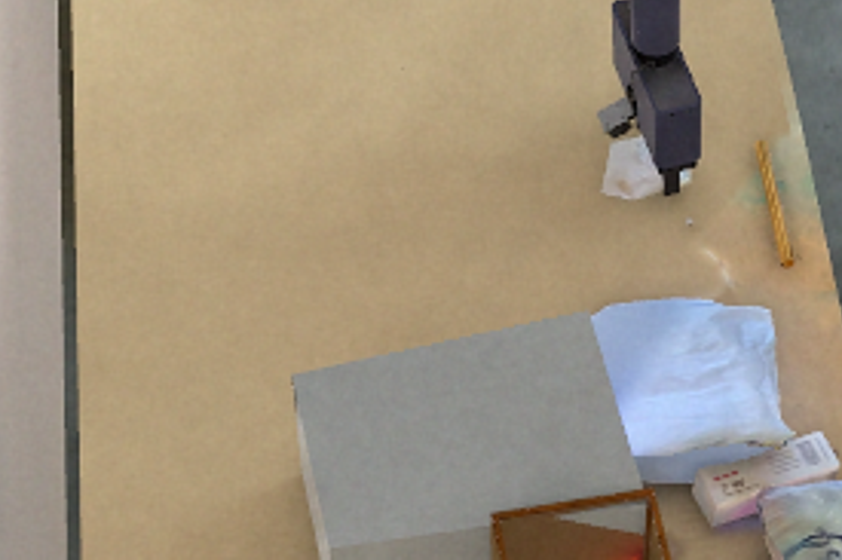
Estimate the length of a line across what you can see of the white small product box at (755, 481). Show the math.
Actual size ~ 13.2 cm
Opposite edges: (695, 501), (835, 455)
Size in pixels = sqrt((835 - 695)**2 + (501 - 455)**2) = 147 px
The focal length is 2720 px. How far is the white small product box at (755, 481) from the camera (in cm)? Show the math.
Depth = focal length * actual size / size in pixels = 2720 * 13.2 / 147 = 244.2 cm
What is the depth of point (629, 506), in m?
2.23
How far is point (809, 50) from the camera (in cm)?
388.7
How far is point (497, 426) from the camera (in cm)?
228.0
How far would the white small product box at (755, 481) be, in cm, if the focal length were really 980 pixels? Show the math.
Depth = focal length * actual size / size in pixels = 980 * 13.2 / 147 = 88.0 cm
